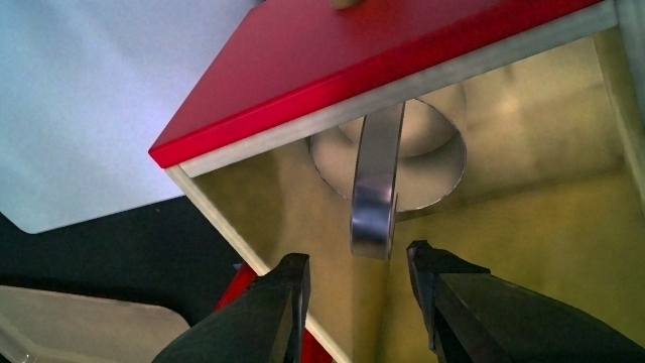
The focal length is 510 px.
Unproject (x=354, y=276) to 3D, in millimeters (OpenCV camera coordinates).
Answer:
(13, 38, 201)

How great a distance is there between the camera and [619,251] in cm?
18.0

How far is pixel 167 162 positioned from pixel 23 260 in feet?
1.024

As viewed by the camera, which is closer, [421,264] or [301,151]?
[421,264]

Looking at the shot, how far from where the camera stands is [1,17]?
22.4cm

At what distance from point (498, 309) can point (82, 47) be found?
209mm

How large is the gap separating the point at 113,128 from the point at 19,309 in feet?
0.865

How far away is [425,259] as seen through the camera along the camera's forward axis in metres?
0.130

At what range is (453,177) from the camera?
0.625 ft

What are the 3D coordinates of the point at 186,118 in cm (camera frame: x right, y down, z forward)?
(-3.6, -1.7, 13.5)

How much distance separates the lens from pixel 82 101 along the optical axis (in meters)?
0.249

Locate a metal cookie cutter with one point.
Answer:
[427, 174]

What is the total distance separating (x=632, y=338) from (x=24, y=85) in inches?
10.80

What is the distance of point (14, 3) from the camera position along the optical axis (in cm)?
21.8

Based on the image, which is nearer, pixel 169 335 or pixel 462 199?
pixel 462 199

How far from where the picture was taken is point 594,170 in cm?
20.9

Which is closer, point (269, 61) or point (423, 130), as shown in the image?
point (269, 61)

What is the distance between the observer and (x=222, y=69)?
0.153 meters
